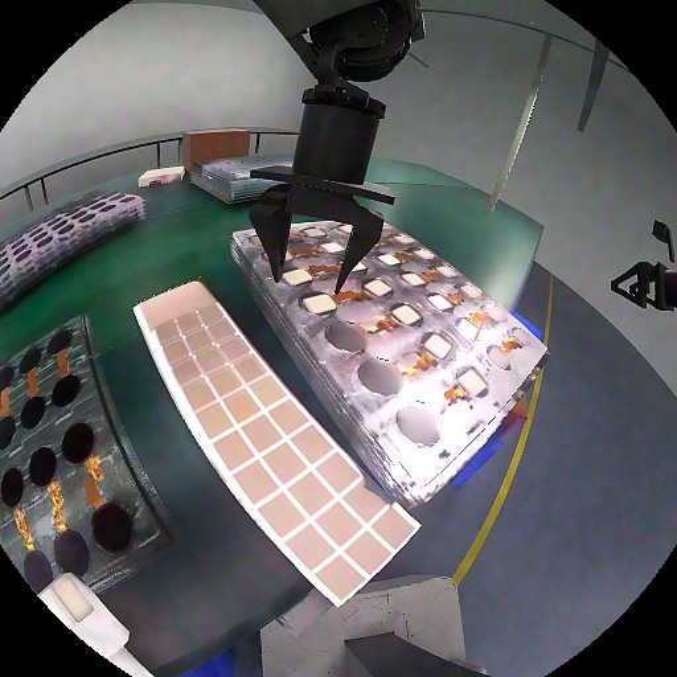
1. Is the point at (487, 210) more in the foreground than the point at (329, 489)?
no
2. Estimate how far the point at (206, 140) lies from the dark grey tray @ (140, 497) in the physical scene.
109.5 cm
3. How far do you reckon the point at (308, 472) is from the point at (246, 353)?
13.5 cm
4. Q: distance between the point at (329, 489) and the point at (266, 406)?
9.1 cm
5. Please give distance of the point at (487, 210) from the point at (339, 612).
167.6 cm
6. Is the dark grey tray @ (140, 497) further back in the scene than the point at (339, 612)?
no
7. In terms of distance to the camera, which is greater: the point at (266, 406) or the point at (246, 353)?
the point at (246, 353)
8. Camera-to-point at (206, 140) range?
74.3 cm
